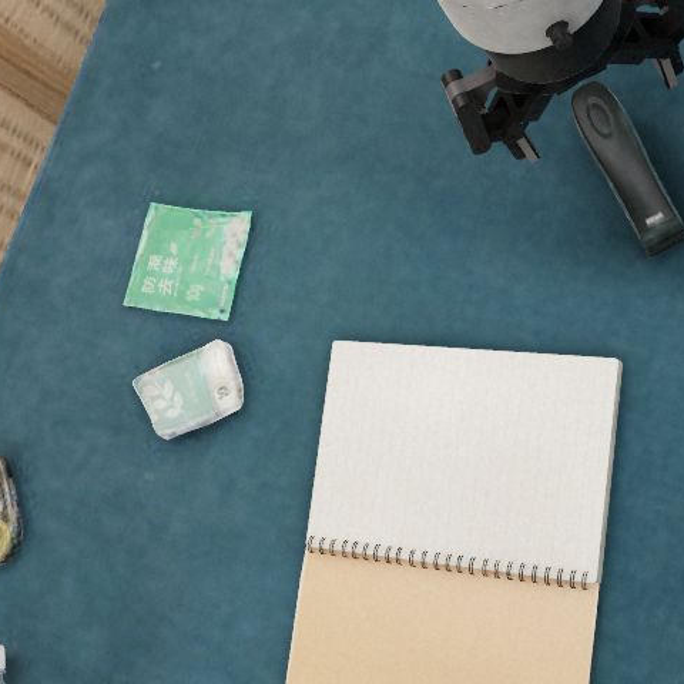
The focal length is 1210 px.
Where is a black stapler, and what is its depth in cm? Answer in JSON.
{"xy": [631, 175], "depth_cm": 79.2}
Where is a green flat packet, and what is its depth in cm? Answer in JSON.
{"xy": [173, 238], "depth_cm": 97.7}
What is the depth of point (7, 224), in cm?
140.5
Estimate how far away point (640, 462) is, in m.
0.788
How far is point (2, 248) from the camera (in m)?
1.407
